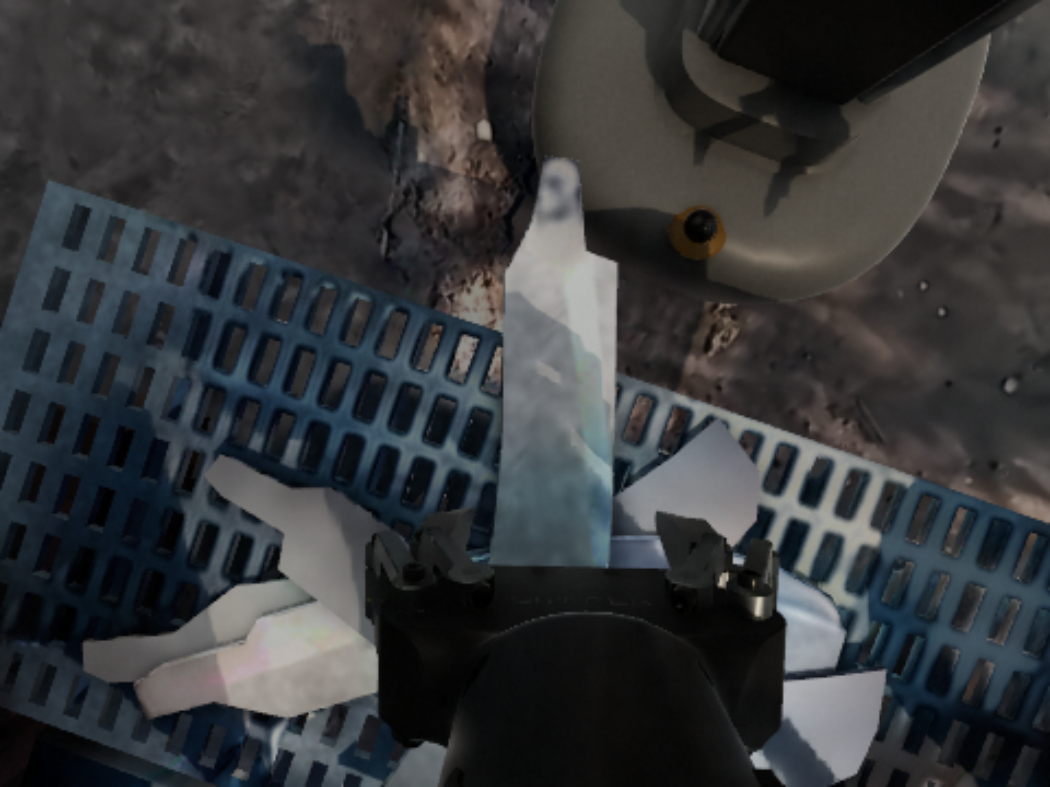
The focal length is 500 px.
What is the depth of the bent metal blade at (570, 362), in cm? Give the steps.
Physical size: about 5.9 cm
Opposite edges: (501, 359), (616, 365)
Size in the image = sqrt((616 - 501)^2 + (365 - 359)^2) = 115 px
Depth = focal length * physical size / size in the image = 500 * 5.9 / 115 = 25.7 cm
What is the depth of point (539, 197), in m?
0.260
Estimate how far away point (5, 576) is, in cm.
27.5
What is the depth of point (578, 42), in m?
0.611
